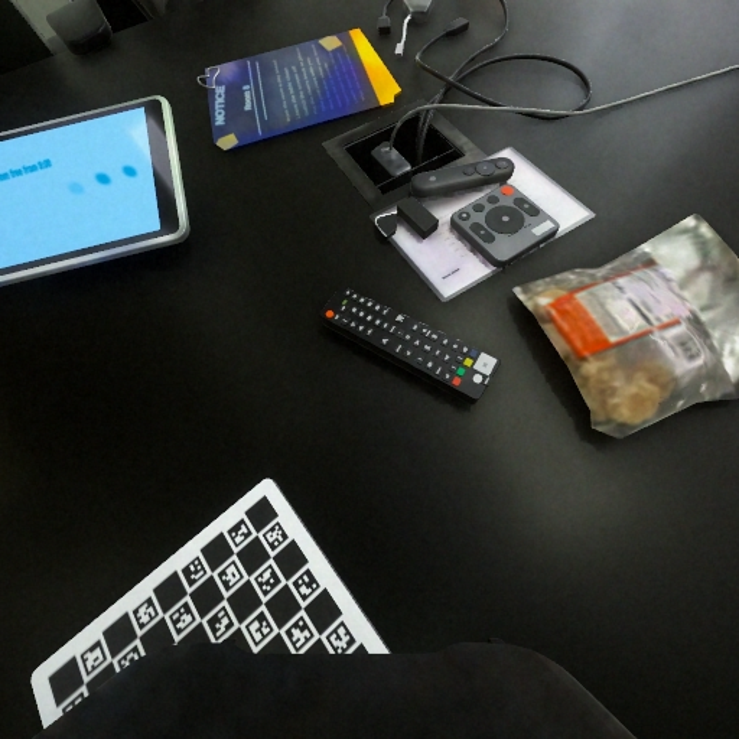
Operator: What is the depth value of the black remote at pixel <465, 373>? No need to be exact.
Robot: Approximately 28cm
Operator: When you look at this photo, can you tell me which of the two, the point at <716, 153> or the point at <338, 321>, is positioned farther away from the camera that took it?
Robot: The point at <716, 153>
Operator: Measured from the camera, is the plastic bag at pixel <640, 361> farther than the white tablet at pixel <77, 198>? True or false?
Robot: False
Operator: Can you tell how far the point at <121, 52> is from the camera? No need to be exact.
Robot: Approximately 60cm
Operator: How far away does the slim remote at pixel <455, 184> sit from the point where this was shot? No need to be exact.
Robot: Approximately 37cm
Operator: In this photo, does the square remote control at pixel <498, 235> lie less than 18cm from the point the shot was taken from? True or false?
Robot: False
